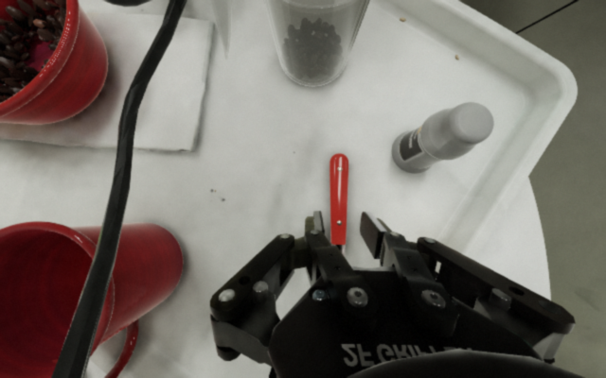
1. Tell me how far into the scene the red bowl at (63, 98) sits, measured from the camera.
About 164 mm.
2. Estimate the distance between the camera and the red handled knife.
About 176 mm.
3. how wide would u say the grey shaker is
About 37 mm.
4. How far away from the viewer does the grey shaker sit?
About 134 mm.
